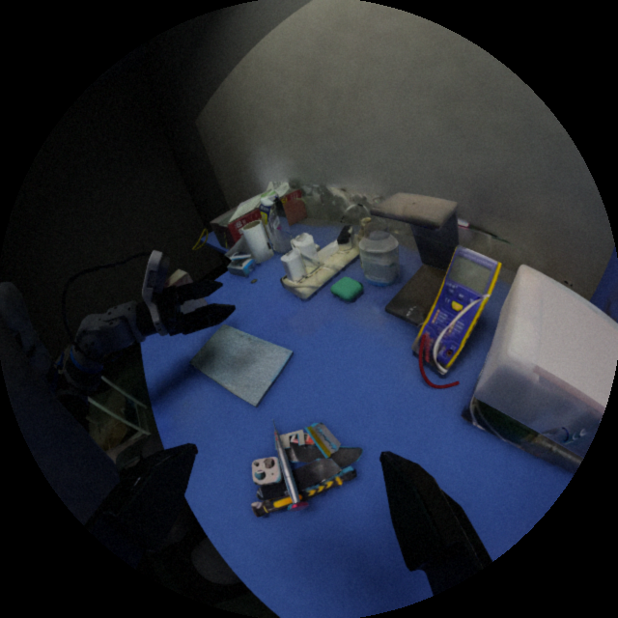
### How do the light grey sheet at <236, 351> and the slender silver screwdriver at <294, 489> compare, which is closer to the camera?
The slender silver screwdriver is in front.

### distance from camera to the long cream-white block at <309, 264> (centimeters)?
The camera is 39.0cm from the long cream-white block at <309, 264>.

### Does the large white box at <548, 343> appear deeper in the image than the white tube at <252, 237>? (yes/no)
no

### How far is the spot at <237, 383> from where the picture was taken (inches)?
Close to 11.5in.

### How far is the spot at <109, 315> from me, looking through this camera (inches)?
7.9in.

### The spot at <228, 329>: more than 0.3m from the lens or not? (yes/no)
yes

